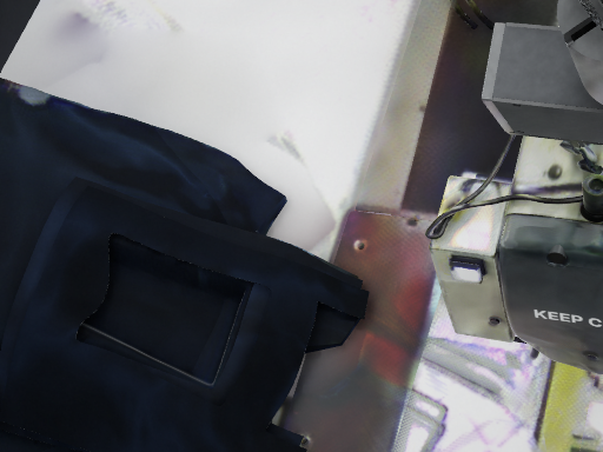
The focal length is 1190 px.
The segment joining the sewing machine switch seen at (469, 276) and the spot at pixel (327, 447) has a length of 32.0 cm.
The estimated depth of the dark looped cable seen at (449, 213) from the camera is 86.3 cm.
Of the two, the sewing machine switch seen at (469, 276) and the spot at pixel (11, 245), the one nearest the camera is the sewing machine switch seen at (469, 276).
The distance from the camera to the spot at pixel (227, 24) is 142.9 cm.
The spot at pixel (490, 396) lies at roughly 110.2 cm from the camera.
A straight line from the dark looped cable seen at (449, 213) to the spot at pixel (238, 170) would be 46.9 cm long.
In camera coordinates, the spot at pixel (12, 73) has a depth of 147.5 cm.
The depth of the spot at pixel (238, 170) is 129.4 cm.
